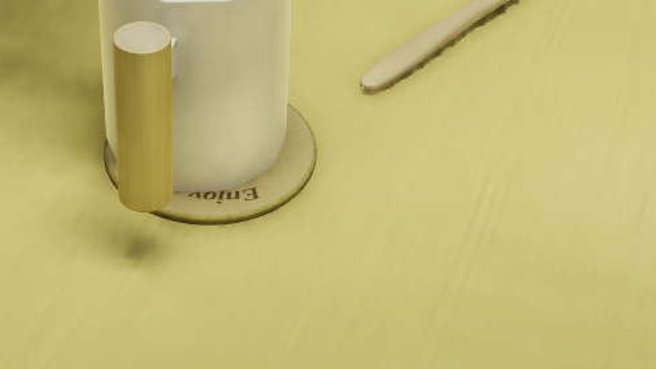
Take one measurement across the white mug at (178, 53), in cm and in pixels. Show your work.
True size ≈ 8.2 cm
Opposite edges: (102, 58), (289, 47)
Apparent size = √((289 − 102)² + (58 − 47)²) = 187 px
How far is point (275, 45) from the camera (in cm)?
65.9
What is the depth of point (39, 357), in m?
0.61
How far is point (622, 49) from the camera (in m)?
0.79
